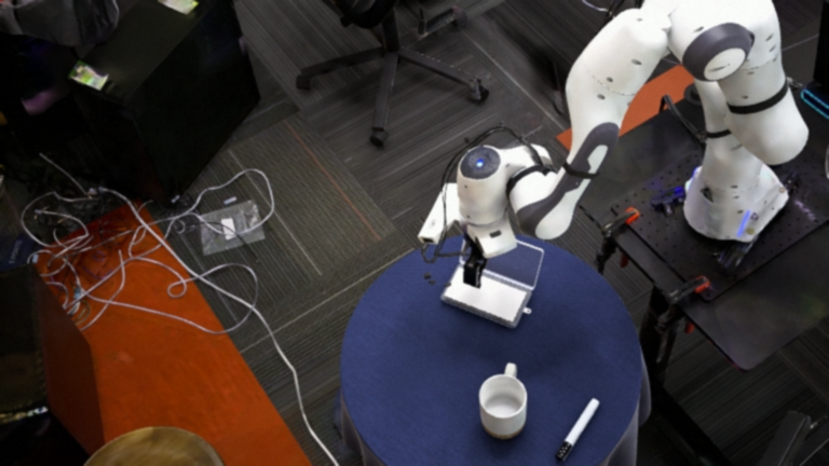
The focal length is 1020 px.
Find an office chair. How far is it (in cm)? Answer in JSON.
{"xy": [393, 51], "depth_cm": 340.0}
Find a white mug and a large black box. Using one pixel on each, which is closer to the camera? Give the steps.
White mug: at (505, 423), depth ≈ 187.8 cm
Large black box: at (172, 88), depth ≈ 300.1 cm
Compare the depths: 187.8 < 300.1
Answer: white mug
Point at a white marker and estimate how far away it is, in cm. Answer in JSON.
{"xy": [580, 424], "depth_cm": 194.1}
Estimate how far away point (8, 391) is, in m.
2.403
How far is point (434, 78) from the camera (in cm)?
349.4
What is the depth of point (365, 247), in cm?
311.8
